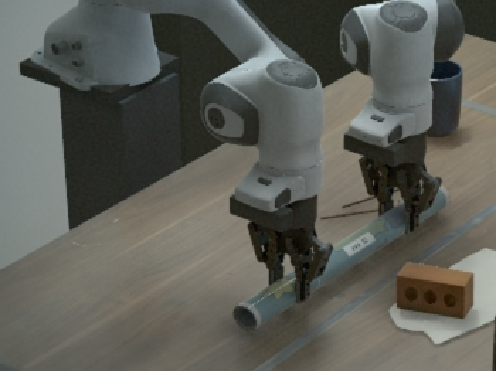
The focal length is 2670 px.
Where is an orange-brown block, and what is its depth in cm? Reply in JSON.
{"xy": [418, 288], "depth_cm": 371.2}
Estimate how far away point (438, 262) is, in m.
3.866
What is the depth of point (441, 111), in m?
4.189
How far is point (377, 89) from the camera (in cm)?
379.8
